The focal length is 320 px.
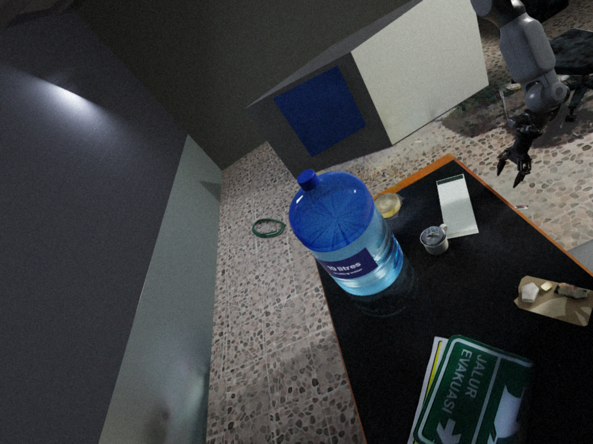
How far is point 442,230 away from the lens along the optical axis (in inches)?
40.81

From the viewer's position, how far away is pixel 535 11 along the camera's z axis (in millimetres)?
1740

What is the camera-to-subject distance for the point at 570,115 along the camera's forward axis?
1.972 meters

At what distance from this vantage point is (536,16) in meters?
1.757

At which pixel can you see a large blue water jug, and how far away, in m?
(366,265), 0.973 m

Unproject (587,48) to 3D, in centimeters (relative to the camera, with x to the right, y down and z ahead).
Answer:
(152.2, -91.0, 164.9)

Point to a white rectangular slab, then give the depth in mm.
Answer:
(450,202), 1170 mm

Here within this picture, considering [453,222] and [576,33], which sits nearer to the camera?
[453,222]

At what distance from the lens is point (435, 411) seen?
2.592 ft

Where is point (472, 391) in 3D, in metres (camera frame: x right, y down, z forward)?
(0.434, 0.418, 0.776)

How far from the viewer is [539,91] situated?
945 mm

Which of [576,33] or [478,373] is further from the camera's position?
[576,33]

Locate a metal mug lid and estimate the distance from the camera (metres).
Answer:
(437, 235), 1.032 metres

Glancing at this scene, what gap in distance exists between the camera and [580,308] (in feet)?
2.520

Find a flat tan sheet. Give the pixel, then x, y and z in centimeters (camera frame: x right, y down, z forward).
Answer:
(542, 301), at (64.0, 20.7, 81.8)

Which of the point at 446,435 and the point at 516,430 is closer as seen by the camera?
the point at 516,430

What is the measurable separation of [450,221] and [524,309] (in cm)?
37.6

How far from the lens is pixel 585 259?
125.8 centimetres

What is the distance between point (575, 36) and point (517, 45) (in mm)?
1324

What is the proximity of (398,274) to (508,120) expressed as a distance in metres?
0.618

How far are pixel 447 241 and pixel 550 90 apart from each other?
52.8 cm
